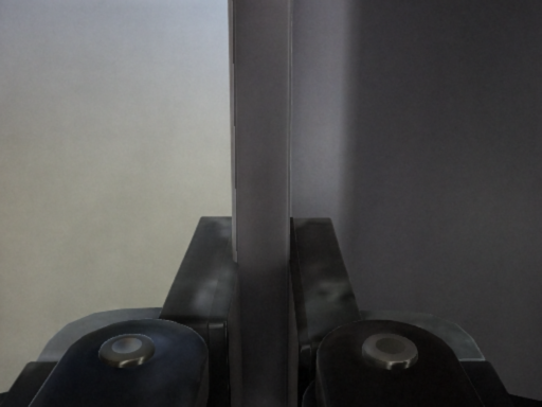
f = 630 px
* **est. distance point (233,77) to point (1,264) (cm):** 14
* **depth to point (1,264) (cm):** 18
* **range to point (222,68) (cm):** 19
* **estimated 3D distance, point (210,372) to point (21,30) (cm):** 14
* **point (233,77) depth estimate (cm):** 7
* **point (21,30) camera range (cm):** 17
